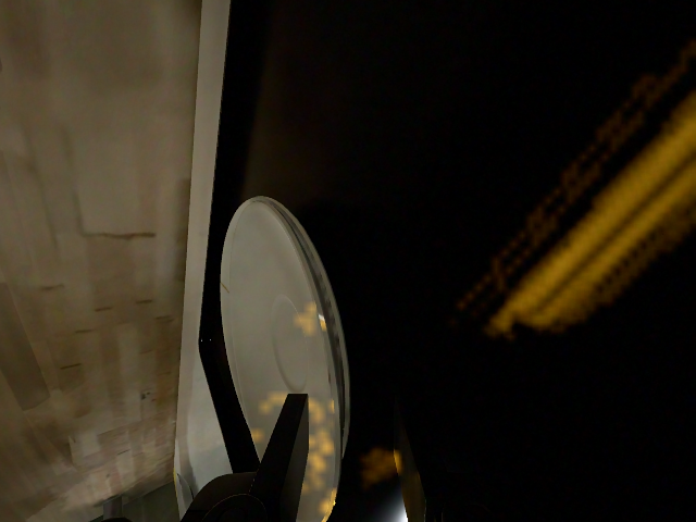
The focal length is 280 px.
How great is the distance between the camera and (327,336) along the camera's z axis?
3.31 inches

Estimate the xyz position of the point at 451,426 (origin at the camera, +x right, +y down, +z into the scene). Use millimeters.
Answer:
(34, 54, 93)

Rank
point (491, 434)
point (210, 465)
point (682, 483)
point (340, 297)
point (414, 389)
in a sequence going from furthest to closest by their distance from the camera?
point (210, 465) > point (340, 297) > point (414, 389) > point (491, 434) > point (682, 483)

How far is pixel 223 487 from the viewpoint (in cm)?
6.2

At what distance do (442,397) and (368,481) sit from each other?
69mm

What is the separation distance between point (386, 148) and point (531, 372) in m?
0.08

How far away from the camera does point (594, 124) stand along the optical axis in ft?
0.20

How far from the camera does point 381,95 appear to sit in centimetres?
10.5

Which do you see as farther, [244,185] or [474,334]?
[244,185]

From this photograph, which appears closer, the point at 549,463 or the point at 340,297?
the point at 549,463

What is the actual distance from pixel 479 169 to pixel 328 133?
7.7 centimetres

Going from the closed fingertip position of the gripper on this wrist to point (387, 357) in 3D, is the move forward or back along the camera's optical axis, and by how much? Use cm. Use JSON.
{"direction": "forward", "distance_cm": 1.8}

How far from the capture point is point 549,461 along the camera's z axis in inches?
2.82

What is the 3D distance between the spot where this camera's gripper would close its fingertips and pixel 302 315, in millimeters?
50

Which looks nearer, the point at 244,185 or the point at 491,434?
the point at 491,434

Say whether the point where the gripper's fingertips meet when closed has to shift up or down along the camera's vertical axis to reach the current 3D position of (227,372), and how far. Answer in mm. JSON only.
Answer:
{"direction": "down", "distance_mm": 65}

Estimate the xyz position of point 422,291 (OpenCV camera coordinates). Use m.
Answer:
(0.026, 0.011, 0.098)

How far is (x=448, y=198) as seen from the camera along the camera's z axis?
8.8 centimetres

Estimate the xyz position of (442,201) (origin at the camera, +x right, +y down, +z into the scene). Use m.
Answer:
(0.030, -0.019, 0.089)

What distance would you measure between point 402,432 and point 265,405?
4.86 inches

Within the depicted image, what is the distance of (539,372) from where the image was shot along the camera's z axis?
0.236ft

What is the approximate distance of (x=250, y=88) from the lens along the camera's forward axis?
197 mm

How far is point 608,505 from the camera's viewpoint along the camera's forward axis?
0.06 m

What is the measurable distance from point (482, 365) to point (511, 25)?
0.09 meters

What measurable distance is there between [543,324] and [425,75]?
0.264 feet

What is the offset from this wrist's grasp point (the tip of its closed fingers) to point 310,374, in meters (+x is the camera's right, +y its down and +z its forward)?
(-0.018, -0.003, 0.032)

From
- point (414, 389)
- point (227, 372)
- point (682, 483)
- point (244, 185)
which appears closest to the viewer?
point (682, 483)
